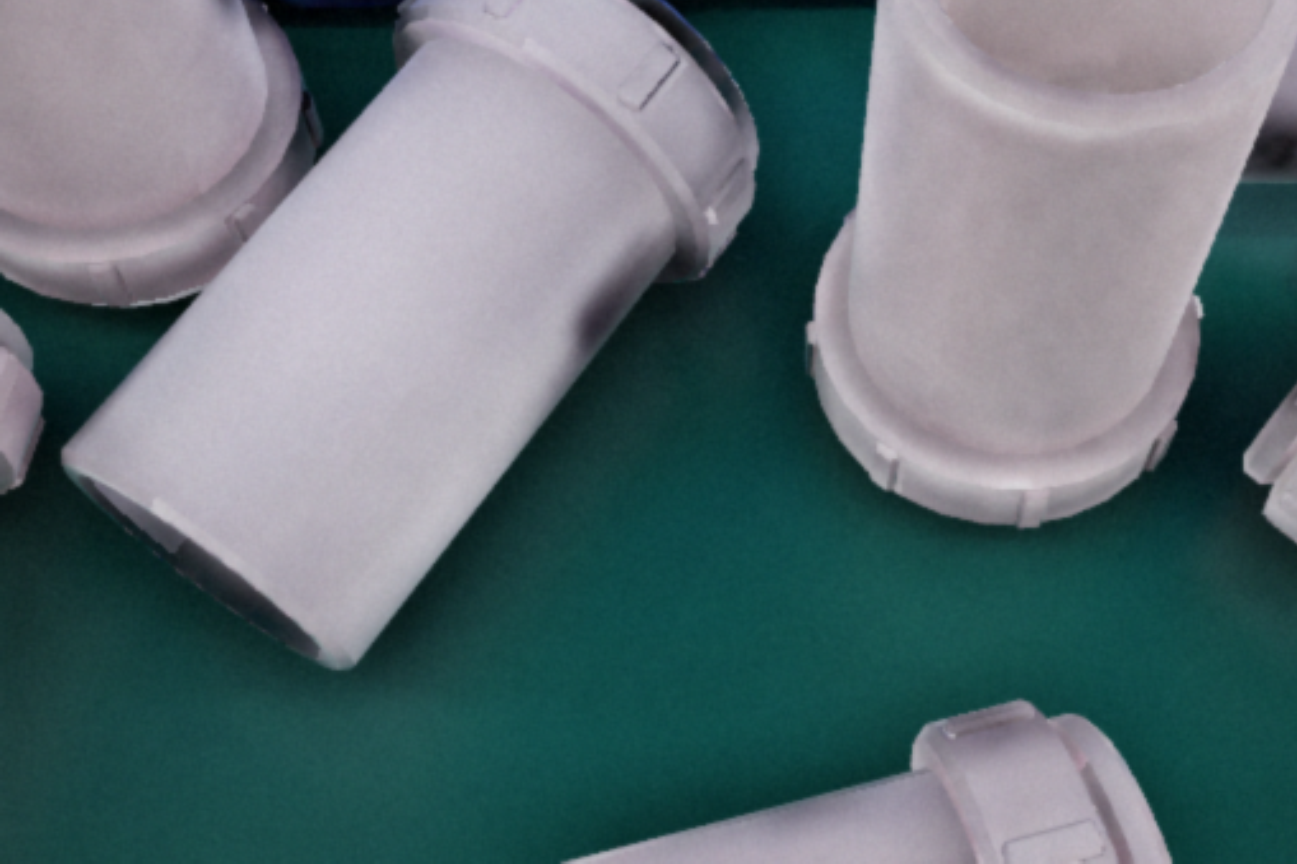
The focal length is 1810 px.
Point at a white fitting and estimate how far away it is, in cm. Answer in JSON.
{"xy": [1089, 169], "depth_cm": 10.2}
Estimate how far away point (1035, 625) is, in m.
0.14
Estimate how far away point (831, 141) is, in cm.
16.0
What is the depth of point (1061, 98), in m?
0.10
